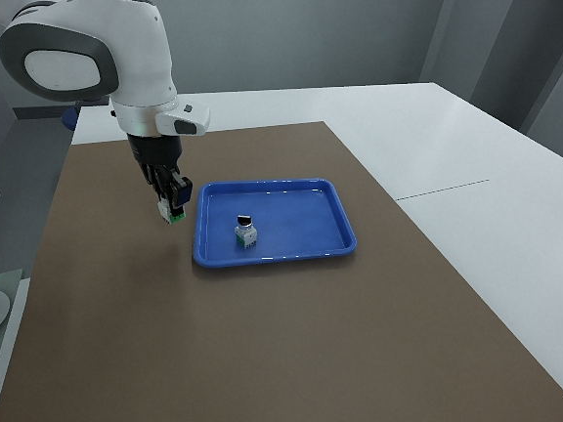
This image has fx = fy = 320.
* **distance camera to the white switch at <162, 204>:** 62.2 cm.
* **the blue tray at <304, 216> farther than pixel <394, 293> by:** 15.8 cm.
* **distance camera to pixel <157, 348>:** 52.2 cm.
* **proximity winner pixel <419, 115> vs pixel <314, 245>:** Pixel <314, 245>.
